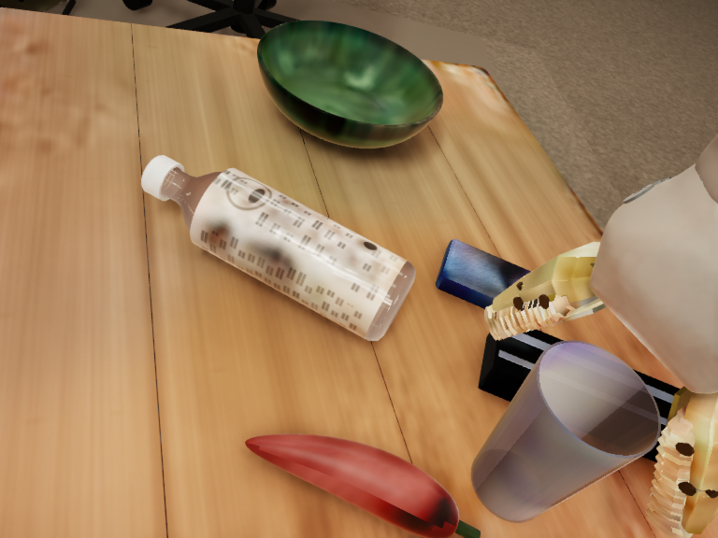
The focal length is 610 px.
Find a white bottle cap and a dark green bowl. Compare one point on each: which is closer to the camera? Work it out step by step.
White bottle cap: at (155, 172), depth ≈ 45.5 cm
Dark green bowl: at (324, 75), depth ≈ 68.0 cm
Comparison: 45.5 < 68.0
Closer: white bottle cap
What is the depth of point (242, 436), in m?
0.381
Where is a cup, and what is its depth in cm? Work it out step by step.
Position in the image: (567, 420)
Edge pixels: (471, 472), (638, 376)
Size in the image = √((638 - 471)² + (472 - 376)²) = 193 px
Real size ≈ 12.1 cm
Depth = focal length · real size / size in the image = 610 · 12.1 / 193 = 38.2 cm
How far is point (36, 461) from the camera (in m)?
0.338
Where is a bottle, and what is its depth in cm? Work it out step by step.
Position in the image: (294, 260)
Edge pixels: (165, 177), (400, 307)
Size in the image = √((400 - 165)² + (307 - 177)²) = 269 px
Real size ≈ 20.1 cm
Depth = focal length · real size / size in the image = 610 · 20.1 / 269 = 45.6 cm
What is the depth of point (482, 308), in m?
0.517
